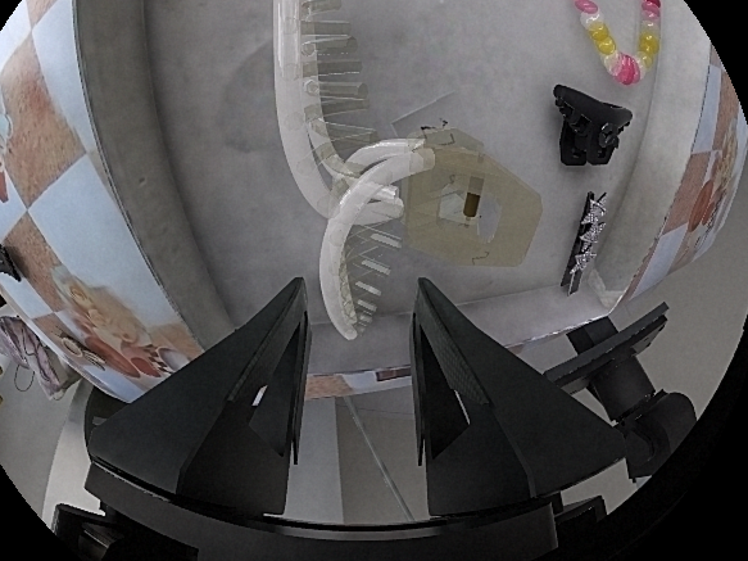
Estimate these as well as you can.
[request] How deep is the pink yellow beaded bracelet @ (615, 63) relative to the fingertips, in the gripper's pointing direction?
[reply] 12 mm
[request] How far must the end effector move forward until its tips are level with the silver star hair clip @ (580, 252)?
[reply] 21 mm
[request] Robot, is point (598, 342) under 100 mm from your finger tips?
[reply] no
